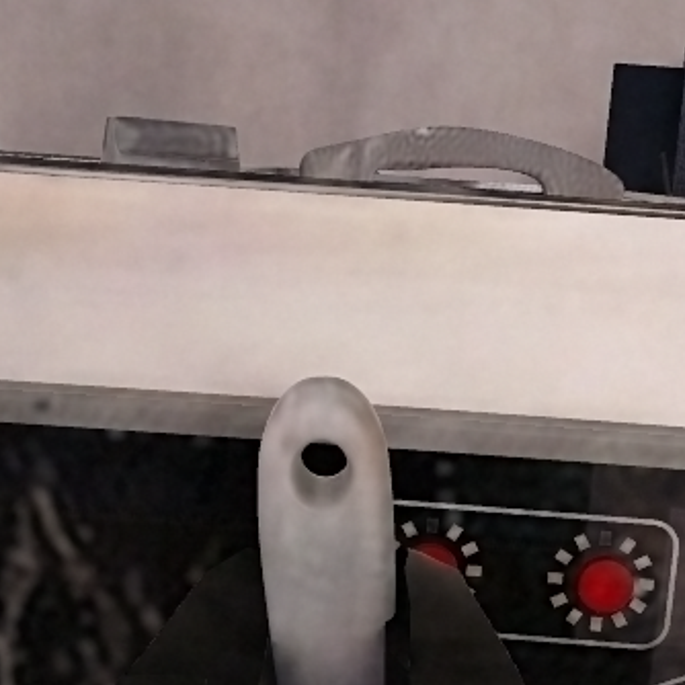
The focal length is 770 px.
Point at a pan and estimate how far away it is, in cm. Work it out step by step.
Position in the image: (320, 519)
Endpoints: (260, 559), (395, 559)
Size in pixels = 395 - 260 = 135 px
True size ≈ 1.9 cm
Depth = focal length · true size / size in pixels = 770 · 1.9 / 135 = 10.8 cm
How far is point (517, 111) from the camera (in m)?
0.827
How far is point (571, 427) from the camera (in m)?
0.162
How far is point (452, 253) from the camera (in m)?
0.161
